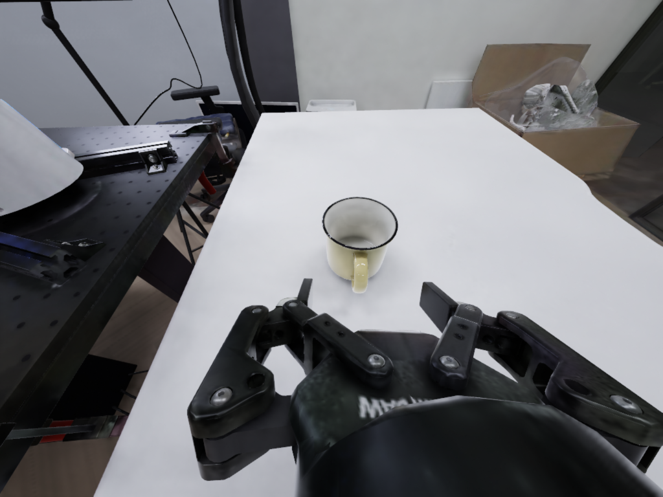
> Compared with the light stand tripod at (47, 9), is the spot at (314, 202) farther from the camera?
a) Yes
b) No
b
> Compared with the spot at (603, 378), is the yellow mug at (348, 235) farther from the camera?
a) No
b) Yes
b
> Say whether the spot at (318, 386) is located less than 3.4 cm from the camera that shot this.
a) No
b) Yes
a
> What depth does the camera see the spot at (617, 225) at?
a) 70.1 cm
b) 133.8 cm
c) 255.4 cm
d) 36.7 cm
d
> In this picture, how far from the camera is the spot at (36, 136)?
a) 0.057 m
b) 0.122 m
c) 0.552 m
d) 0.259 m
d
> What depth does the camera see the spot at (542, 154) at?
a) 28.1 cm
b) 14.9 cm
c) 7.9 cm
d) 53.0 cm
d
